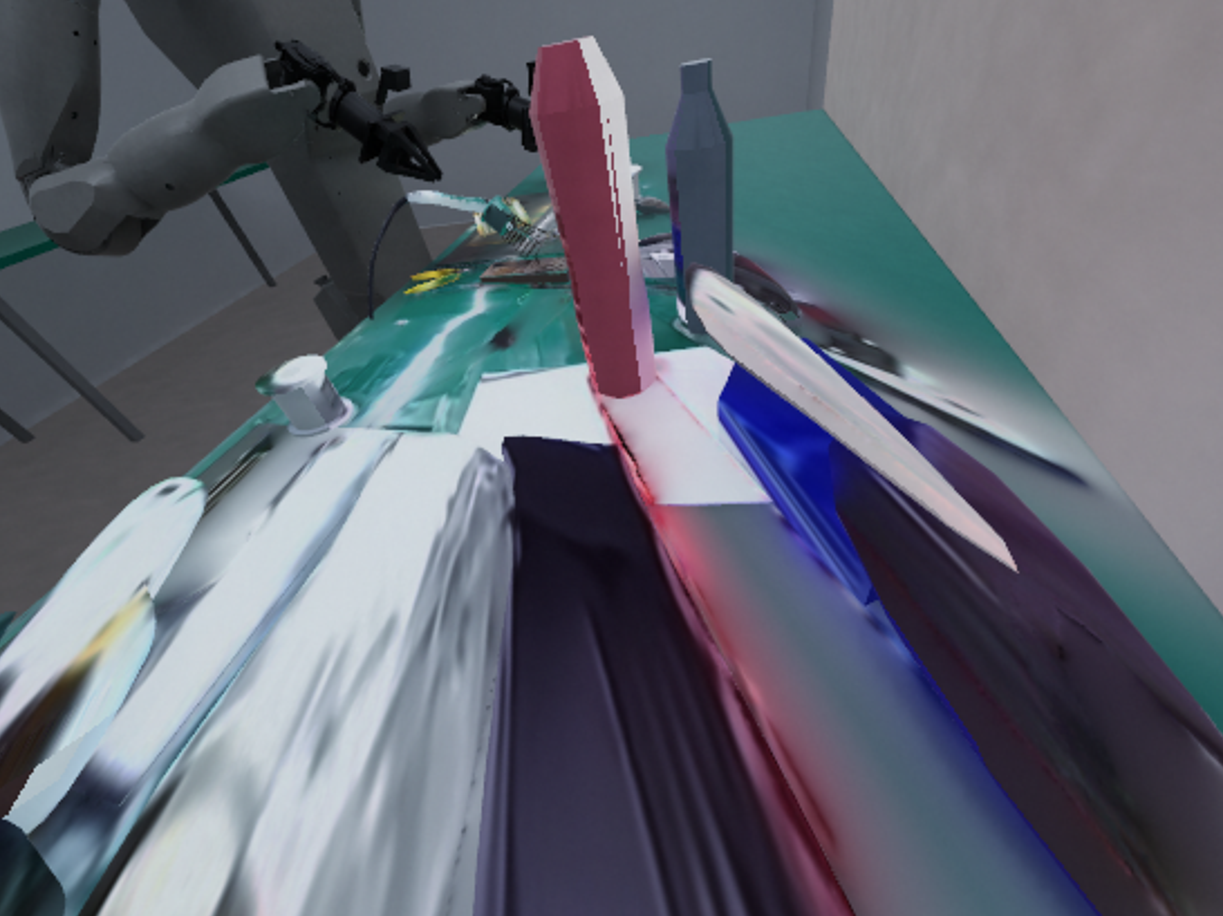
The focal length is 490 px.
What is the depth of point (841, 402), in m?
0.267
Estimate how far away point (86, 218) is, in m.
0.761
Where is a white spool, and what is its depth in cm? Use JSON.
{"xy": [294, 395], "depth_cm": 53.4}
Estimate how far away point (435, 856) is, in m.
0.240
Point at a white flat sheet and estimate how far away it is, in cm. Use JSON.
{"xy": [641, 426], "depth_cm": 47.9}
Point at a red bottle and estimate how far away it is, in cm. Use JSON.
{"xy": [599, 263], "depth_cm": 41.9}
